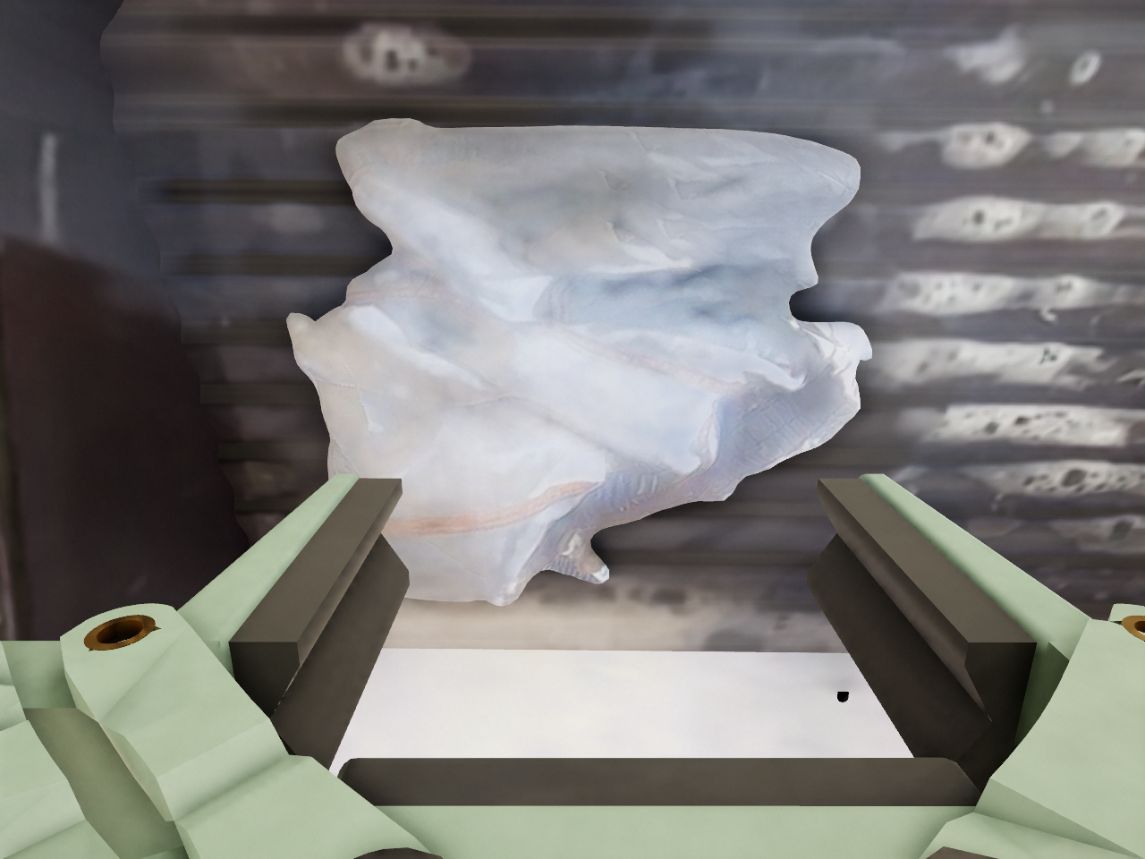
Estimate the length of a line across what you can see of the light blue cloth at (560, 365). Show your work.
Physical size ≈ 15.0 cm
Endpoints: (294, 356), (855, 376)
Size in pixels = √((855 - 294)² + (376 - 356)²) = 561 px
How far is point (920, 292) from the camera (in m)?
0.201
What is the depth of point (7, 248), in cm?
15.8
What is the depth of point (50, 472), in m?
0.170
